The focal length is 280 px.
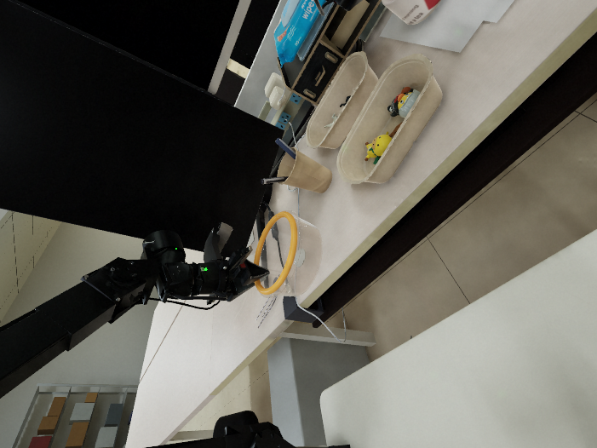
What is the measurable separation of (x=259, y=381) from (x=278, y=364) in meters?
1.13

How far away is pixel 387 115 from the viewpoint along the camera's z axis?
1.523 ft

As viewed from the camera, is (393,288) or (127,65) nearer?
(127,65)

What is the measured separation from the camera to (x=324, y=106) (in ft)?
2.00

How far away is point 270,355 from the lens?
4.090ft

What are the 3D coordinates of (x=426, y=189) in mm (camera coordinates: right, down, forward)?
(174, -47, 392)

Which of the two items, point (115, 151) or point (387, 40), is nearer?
point (387, 40)

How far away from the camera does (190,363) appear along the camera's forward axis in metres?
1.10

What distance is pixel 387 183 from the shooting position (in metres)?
0.43

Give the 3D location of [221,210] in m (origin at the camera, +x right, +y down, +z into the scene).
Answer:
(-0.192, -0.033, 0.711)

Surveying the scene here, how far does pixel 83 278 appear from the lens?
1.173 feet

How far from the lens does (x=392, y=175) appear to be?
0.42m

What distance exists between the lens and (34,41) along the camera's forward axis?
1.661 ft

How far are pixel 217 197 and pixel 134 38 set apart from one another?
355mm

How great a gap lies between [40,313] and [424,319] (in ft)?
3.84

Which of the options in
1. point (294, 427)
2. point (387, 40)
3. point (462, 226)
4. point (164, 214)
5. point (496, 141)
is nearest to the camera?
point (496, 141)

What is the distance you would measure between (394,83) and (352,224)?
0.749 ft
